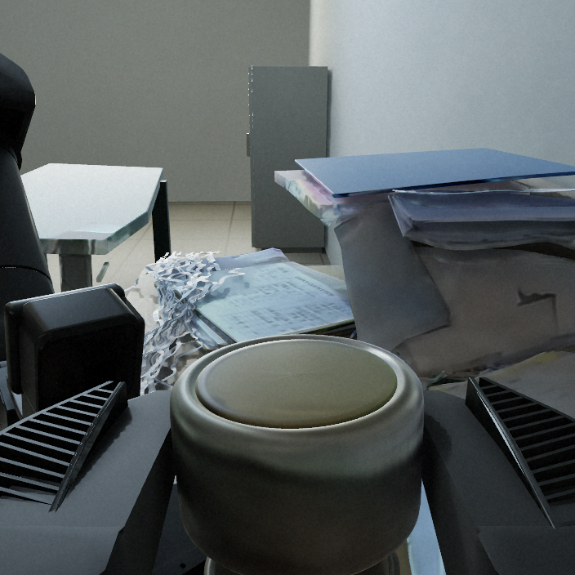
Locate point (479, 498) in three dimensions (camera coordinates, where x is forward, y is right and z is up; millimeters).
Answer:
(114, 36, -40)

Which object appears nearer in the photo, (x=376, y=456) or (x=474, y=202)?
(x=376, y=456)

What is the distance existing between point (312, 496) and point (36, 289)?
0.345 m

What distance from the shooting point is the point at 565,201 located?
62.2 cm

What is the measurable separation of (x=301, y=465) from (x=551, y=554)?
47 millimetres

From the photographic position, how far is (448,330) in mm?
644

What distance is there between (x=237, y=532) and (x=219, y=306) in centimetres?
64.8

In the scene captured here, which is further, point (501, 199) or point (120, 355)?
point (501, 199)

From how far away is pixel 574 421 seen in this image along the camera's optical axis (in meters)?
0.136

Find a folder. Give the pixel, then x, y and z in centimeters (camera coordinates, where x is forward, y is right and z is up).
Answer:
[447,202], at (60.5, 16.1, 8.5)

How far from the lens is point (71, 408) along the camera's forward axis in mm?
144

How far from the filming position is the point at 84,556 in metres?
0.098

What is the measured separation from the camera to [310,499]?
123mm

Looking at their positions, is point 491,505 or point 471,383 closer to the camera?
point 491,505

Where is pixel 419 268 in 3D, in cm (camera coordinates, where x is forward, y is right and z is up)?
(63.1, 13.8, 2.0)

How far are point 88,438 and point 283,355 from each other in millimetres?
53

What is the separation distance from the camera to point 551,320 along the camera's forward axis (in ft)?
2.093

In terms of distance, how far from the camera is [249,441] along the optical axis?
122 mm
